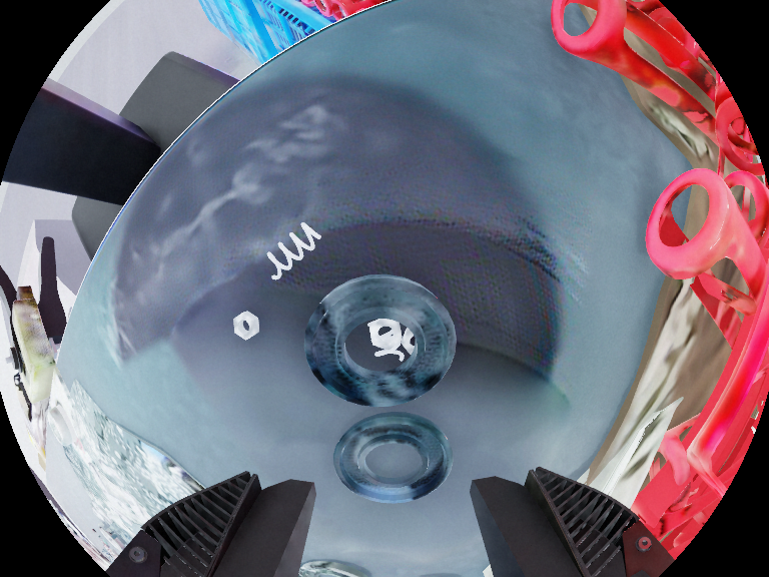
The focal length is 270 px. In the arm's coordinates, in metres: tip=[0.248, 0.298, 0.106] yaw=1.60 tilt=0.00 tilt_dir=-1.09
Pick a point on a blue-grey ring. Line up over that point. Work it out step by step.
Blue-grey ring: pixel (437, 460)
Going straight down, the gripper lands at: (392, 458)
Gap right in the picture ≈ 0.018 m
Gap up in the picture ≈ 0.000 m
Picture right, in the arm's axes = (cos(yaw), sin(yaw)) = (cos(1.60), sin(1.60)) = (-0.029, 1.000)
Picture up, in the arm's axes = (-sin(yaw), cos(yaw)) = (-1.000, -0.029)
Move = gap right · picture right + gap up · picture up = 0.018 · (-0.029, 1.000) + 0.000 · (-1.000, -0.029) = (-0.001, 0.018) m
Goal = tip + move = (0.248, 0.298) + (-0.001, 0.018) = (0.247, 0.316) m
Length of the move = √((-0.001)² + 0.018²) = 0.018 m
Lined up to begin with (within 0.02 m)? 0.018 < 0.02, so yes
